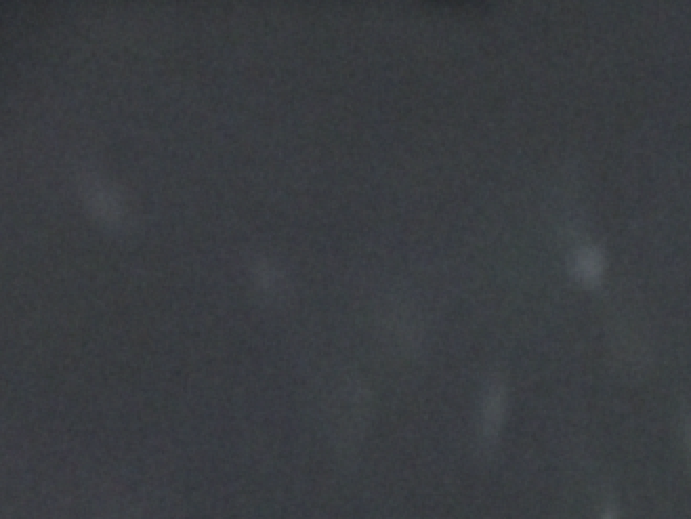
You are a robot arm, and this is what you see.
I'm wondering how far the spot at pixel 366,375 is from the spot at pixel 408,162.
Options: 1.6 in | 0.3 in | 0.7 in | 3.4 in
Answer: 1.6 in
The spot at pixel 616,475 closer than 3 in to the lens?
Options: Yes | No
Answer: No
depth of the spot at pixel 366,375
Options: 7.5 in | 3.4 in
Answer: 7.5 in
camera to the spot at pixel 561,45 distance pls
Options: 11.8 in | 7.1 in
Answer: 7.1 in
What depth would a depth sensor at the camera report for the spot at pixel 563,291?
Options: 7.5 in | 12.7 in
Answer: 7.5 in
Tell me the distance from the viewpoint to the spot at pixel 408,162.
Options: 11.0 in | 17.0 in | 7.1 in
Answer: 7.1 in
